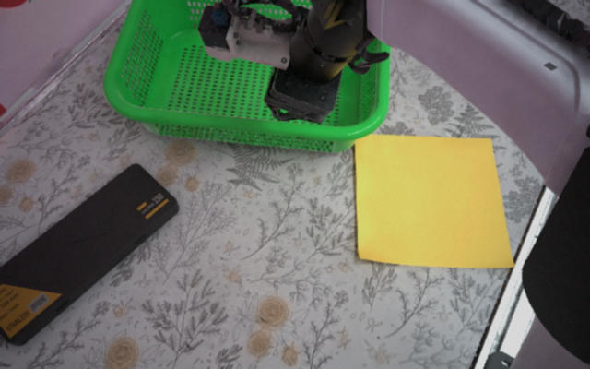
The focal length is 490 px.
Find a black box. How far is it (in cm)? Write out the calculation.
Pixel: (89, 227)
Edge pixels: (53, 226), (99, 280)
Apparent span = √((99 - 53)² + (280 - 226)²) = 71 px
Real span ≈ 9.4 cm
Depth = focal length × real span / apparent span = 490 × 9.4 / 71 = 64.9 cm
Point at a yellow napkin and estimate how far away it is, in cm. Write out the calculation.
Pixel: (435, 220)
Edge pixels: (356, 198), (502, 203)
Apparent span = √((502 - 356)² + (203 - 198)²) = 146 px
Real span ≈ 20.0 cm
Depth = focal length × real span / apparent span = 490 × 20.0 / 146 = 67.1 cm
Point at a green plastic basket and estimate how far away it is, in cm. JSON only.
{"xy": [366, 94], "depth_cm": 70.6}
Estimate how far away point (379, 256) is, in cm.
63.6
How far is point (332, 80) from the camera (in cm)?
49.6
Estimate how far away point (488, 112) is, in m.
0.272
